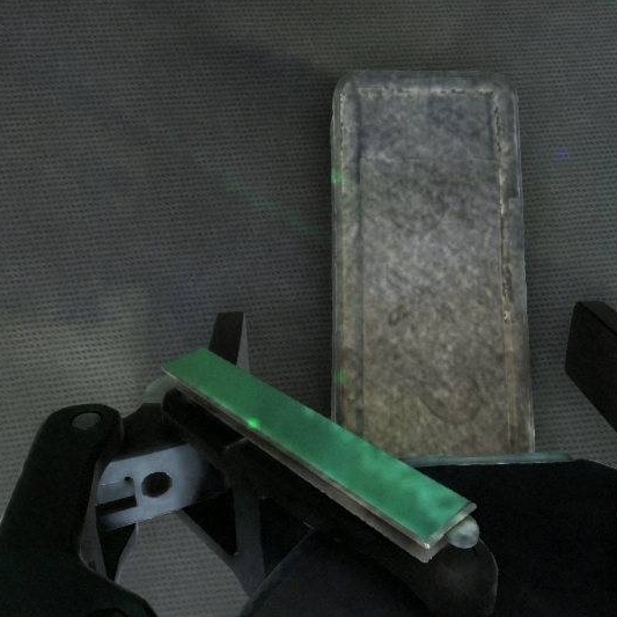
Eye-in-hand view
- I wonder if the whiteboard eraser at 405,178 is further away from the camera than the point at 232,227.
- No.
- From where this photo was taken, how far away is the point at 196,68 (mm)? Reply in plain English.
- Roughly 194 millimetres.
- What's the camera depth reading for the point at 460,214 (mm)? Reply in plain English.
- That's 163 millimetres.
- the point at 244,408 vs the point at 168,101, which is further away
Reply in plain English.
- The farther one is the point at 168,101.
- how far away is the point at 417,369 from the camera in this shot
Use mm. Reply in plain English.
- The depth is 158 millimetres.
